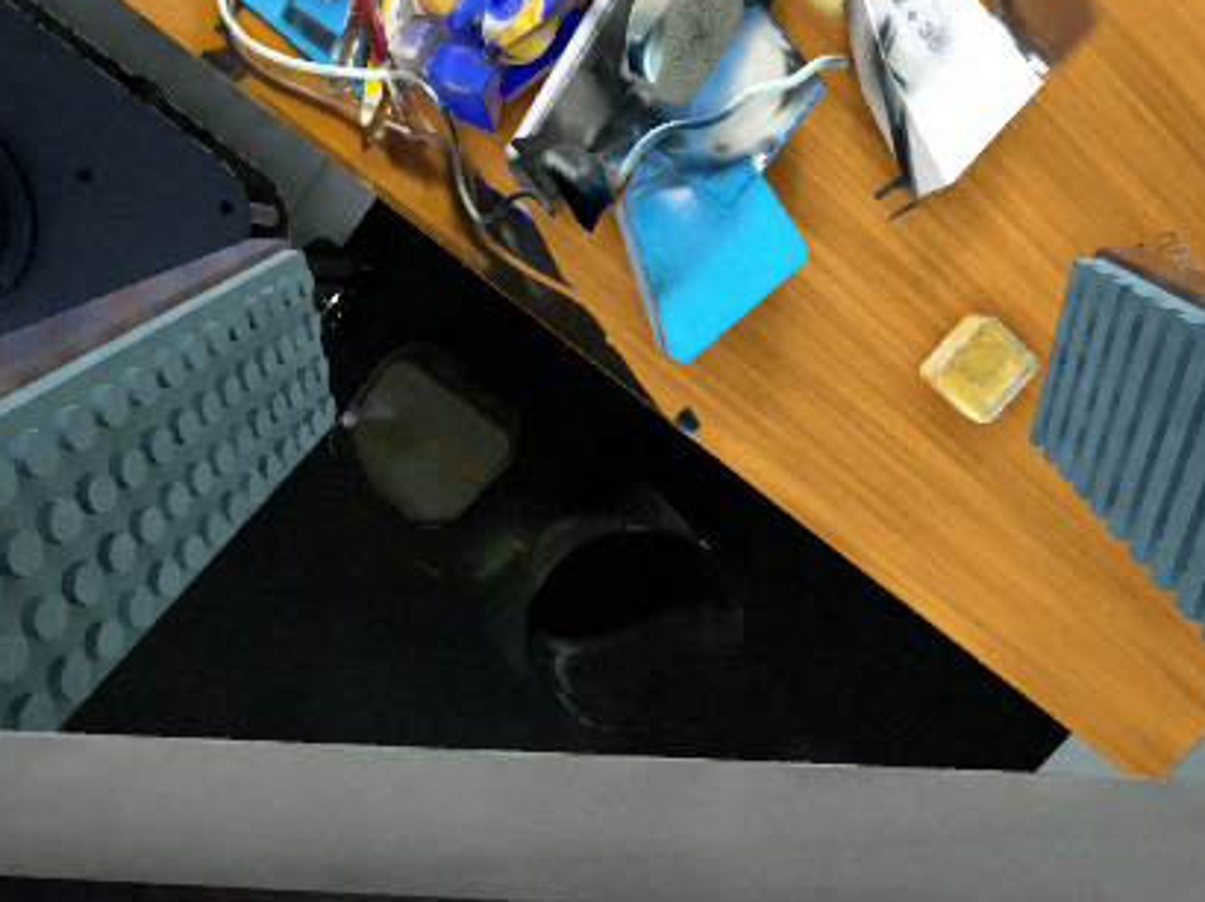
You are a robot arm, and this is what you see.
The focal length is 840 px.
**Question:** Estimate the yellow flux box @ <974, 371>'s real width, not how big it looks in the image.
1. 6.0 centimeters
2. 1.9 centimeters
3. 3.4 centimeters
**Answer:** 1

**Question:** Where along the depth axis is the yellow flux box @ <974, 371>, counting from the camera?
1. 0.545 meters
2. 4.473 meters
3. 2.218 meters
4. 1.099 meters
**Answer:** 1

